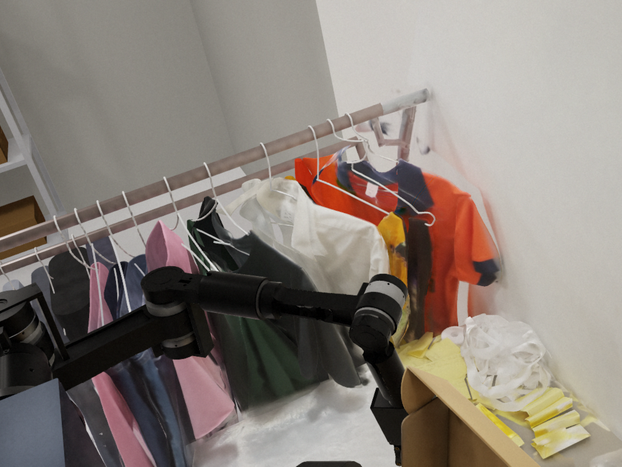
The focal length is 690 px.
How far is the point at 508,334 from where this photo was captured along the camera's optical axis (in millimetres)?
1432

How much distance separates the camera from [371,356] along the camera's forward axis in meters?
0.98

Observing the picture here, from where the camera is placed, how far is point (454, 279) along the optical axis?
4.911 feet

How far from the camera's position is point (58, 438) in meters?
0.72

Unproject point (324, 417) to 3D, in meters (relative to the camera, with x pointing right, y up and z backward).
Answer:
(0.028, -0.382, -1.435)

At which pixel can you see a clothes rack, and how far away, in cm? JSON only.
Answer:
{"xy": [406, 105], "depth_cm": 144.2}

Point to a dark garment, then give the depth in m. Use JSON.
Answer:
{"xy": [425, 248], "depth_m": 1.442}

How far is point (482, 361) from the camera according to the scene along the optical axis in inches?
56.33

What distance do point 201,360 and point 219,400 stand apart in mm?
88

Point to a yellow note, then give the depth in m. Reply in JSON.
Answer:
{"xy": [438, 350], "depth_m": 1.509}

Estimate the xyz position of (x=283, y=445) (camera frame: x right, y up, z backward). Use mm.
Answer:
(-56, -429, -1392)

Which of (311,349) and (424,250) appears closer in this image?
(311,349)

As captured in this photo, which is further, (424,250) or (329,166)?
(329,166)

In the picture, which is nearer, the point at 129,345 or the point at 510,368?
the point at 129,345

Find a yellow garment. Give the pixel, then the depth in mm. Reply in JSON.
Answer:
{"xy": [392, 226], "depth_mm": 1378}

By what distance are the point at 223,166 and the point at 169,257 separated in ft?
0.73

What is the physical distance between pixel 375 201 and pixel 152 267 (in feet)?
1.64

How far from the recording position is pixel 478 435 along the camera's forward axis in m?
0.75

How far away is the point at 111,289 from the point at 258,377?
37.5 cm

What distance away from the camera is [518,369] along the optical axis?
4.553ft

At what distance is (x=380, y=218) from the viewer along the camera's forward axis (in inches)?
60.67
